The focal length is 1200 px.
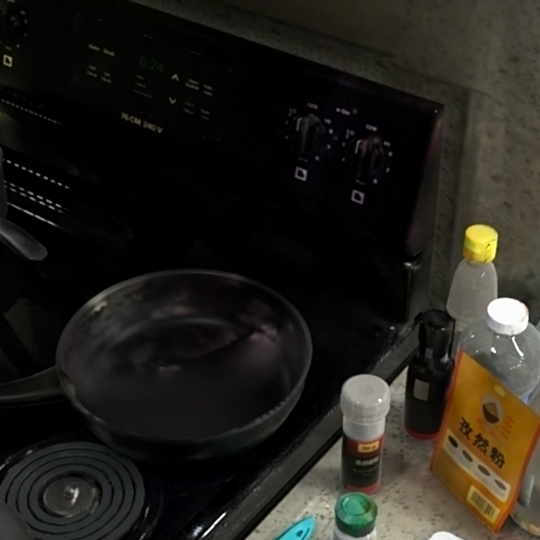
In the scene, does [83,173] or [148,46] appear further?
[83,173]

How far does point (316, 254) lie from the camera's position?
4.693 feet

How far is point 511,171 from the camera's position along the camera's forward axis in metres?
1.342

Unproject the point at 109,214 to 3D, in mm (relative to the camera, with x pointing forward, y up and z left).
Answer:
(1578, 73, 210)

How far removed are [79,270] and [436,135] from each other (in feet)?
1.649

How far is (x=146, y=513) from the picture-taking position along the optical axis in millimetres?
1191

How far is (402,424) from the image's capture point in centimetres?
135.2

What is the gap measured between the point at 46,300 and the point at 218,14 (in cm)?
40.8

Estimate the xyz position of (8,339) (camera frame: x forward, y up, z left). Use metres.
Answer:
(1.410, -0.082, 0.309)

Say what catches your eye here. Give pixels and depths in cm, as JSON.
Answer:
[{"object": "yellow spice packet", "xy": [476, 457], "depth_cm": 122.6}, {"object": "frying pan", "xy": [186, 386], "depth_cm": 132.1}, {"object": "spice jar", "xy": [354, 437], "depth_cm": 122.3}]

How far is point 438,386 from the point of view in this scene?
1.286m

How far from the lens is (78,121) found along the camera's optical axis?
157.5cm

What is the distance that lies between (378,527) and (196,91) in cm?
54.5

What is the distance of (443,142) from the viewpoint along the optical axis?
1376 millimetres

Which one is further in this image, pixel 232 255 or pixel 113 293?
pixel 232 255

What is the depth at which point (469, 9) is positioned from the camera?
1268 millimetres

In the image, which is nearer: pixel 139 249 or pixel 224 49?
pixel 224 49

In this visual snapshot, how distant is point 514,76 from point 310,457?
1.508 feet
